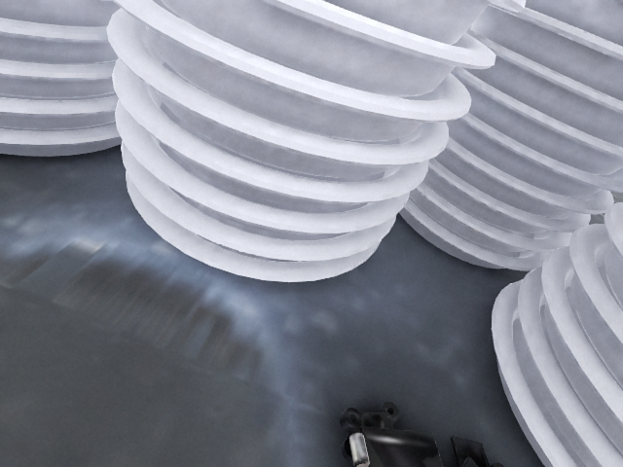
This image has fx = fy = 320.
### farther from camera: the spot at pixel [241, 25] or the spot at pixel [265, 250]?
spot at pixel [265, 250]

### The spot at pixel [327, 8] or the spot at pixel [336, 65]: which one is farther away from the camera?
spot at pixel [336, 65]

### How far back from the lens is the spot at pixel [304, 242]? Answer in inches. Leave out the unit.
6.4

